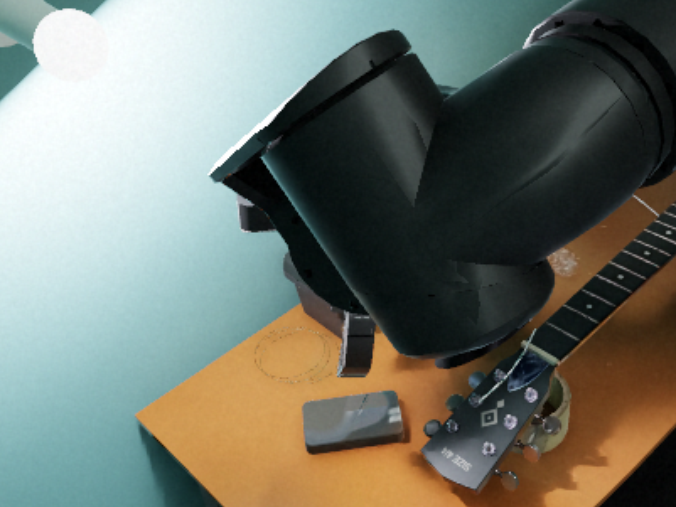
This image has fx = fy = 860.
### Range to the surface at <56, 263> in cm?
82.1 cm

### Can you tell how far the dark grey rectangular block near <376, 408> is from the camera in cm?
92.7 cm

### How far from the camera would you say the surface at <159, 361> is in cm?
97.1 cm

### Which is the more distant of the surface at <166, 484> and the surface at <464, 108>?
the surface at <166, 484>

### what depth is the surface at <407, 117> at
Use cm.
32.3 cm

